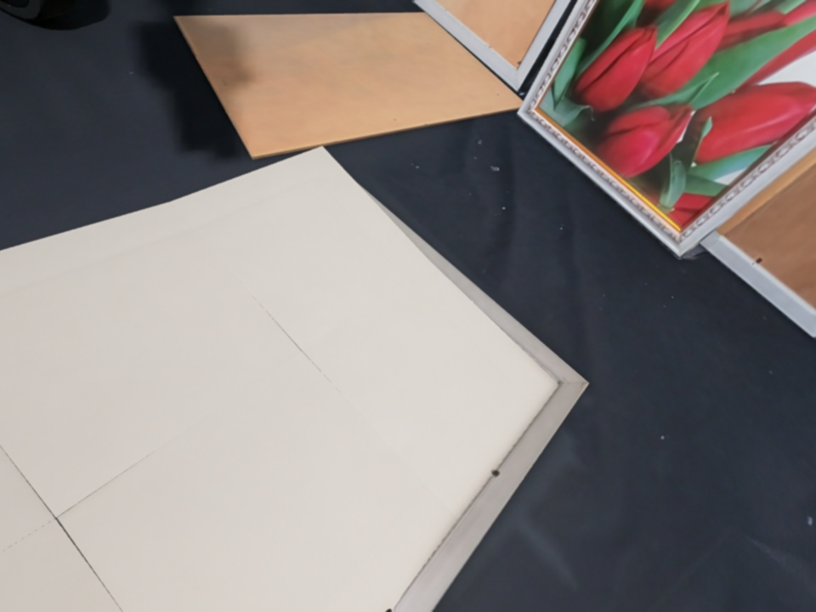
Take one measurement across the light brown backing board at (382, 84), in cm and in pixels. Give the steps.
Physical span ≈ 44.8 cm
Opposite edges: (212, 87), (503, 83)
Span in pixels = √((503 − 212)² + (87 − 83)²) = 291 px
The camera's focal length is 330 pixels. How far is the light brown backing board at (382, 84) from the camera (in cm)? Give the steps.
Distance from the camera = focal length × physical span / span in pixels = 330 × 44.8 / 291 = 50.8 cm
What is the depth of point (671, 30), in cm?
39.8
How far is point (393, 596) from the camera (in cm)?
20.7
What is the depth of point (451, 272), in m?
0.35
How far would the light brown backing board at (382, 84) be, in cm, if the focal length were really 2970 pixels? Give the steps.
Distance from the camera = focal length × physical span / span in pixels = 2970 × 44.8 / 291 = 457.2 cm
